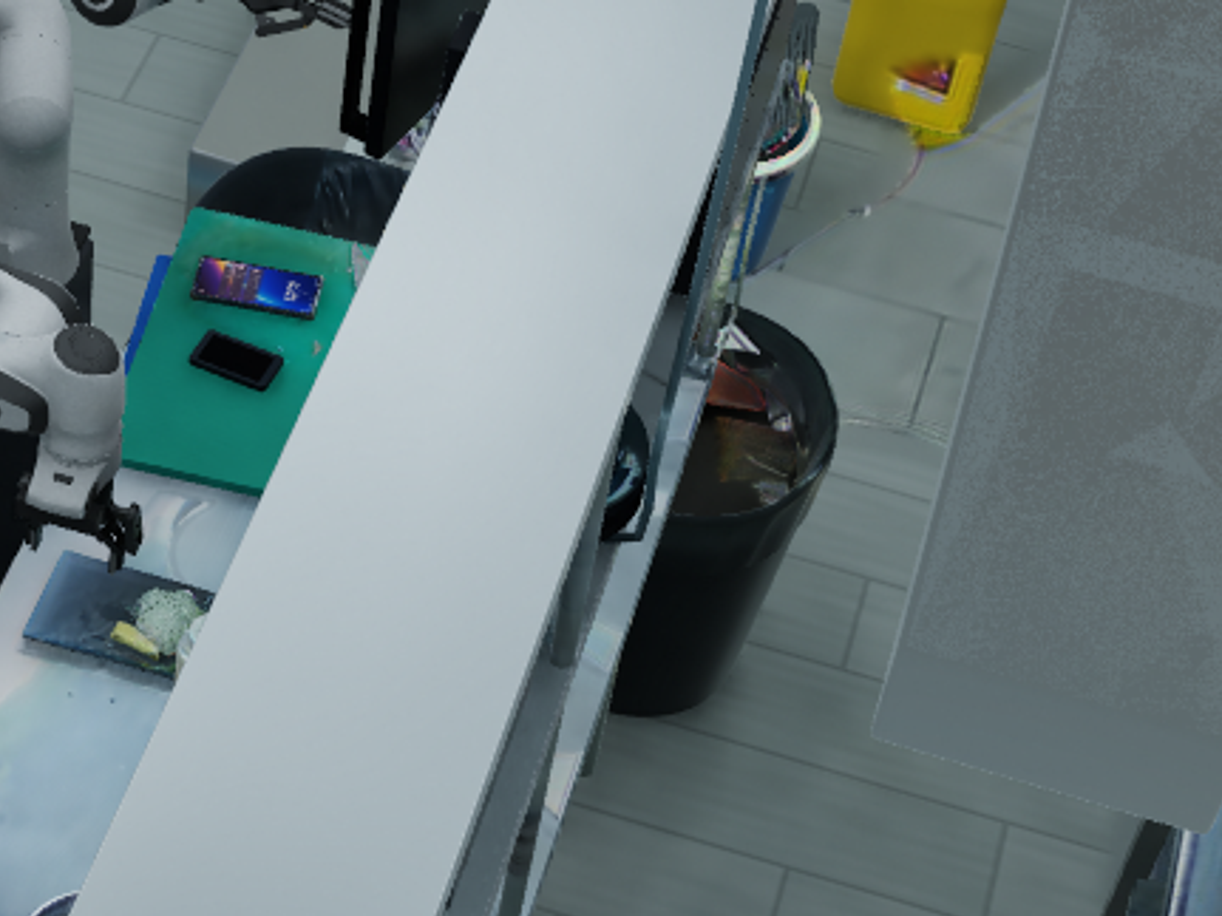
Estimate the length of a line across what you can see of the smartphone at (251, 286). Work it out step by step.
True size ~ 16.7 cm
Edge pixels: (196, 276), (320, 299)
Apparent size = sqrt((320 - 196)**2 + (299 - 276)**2) = 126 px
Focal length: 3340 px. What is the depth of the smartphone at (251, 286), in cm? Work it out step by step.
Depth = focal length * true size / apparent size = 3340 * 16.7 / 126 = 442.7 cm
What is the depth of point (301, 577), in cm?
284.1
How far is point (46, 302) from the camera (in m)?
3.562
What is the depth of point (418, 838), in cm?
267.1
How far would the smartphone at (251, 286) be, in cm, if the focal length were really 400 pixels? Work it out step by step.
Depth = focal length * true size / apparent size = 400 * 16.7 / 126 = 53.0 cm
